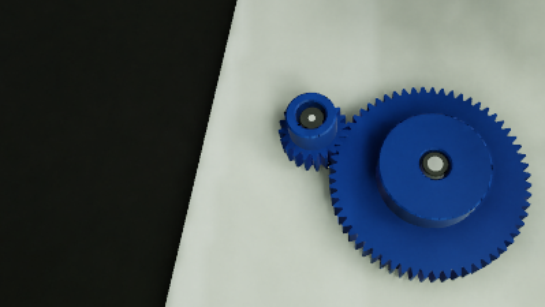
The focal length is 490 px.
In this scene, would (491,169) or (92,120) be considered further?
(92,120)

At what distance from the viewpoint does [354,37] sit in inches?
7.12

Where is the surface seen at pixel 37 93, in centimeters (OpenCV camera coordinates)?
(-8.7, -2.3, 19.8)

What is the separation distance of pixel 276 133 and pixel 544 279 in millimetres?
97

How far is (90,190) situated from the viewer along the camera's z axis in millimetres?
180

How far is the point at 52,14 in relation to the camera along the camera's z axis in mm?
211

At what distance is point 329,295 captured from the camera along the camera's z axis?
0.488 feet

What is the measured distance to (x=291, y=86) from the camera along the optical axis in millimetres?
177

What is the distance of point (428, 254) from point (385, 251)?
0.01m

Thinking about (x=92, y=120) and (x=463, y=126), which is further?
(x=92, y=120)

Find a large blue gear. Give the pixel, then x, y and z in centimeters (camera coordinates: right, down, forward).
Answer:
(398, 235), at (3.7, 2.4, 14.2)

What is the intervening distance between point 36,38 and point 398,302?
170 mm

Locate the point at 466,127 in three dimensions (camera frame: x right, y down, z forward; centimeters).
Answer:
(5.8, -0.8, 14.0)

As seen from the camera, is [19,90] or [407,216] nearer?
[407,216]

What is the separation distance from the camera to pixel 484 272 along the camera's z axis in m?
0.14

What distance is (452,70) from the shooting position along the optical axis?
17.0 cm

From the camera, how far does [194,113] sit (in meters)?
0.19
